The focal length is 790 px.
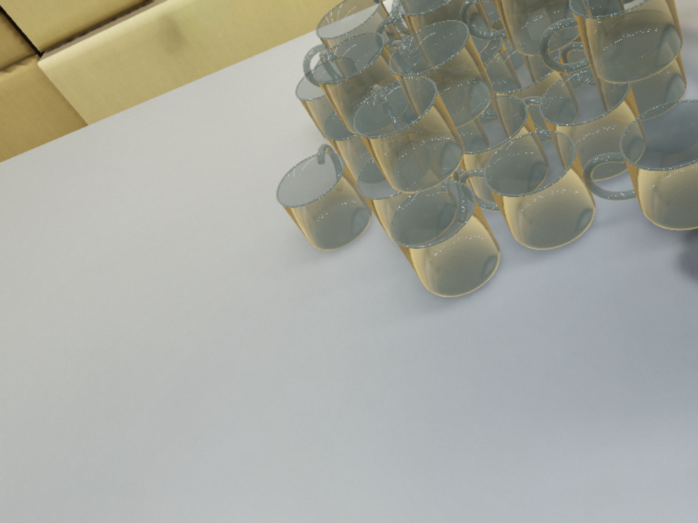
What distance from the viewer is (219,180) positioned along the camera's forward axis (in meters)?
0.72

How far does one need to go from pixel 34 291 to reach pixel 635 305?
21.71 inches

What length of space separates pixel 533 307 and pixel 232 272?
0.835 feet

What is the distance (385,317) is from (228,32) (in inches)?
19.28

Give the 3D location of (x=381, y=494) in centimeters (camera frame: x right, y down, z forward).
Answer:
(1.7, 12.2, 41.4)

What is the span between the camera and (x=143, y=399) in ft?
1.84

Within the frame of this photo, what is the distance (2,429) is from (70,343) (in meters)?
0.08

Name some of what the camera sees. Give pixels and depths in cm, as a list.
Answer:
- mug (523, 178): 49.6 cm

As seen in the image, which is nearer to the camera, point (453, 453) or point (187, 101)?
point (453, 453)

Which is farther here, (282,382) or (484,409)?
(282,382)

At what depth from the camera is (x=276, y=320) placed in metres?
0.55

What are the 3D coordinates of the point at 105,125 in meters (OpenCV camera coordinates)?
(-0.288, -0.161, 0.939)

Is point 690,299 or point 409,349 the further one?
point 409,349

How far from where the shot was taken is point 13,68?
0.97 metres

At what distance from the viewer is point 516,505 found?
1.228 ft

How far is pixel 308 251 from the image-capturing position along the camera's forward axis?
1.921 ft

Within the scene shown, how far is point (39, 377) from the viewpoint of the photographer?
25.25 inches

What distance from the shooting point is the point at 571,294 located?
443 mm
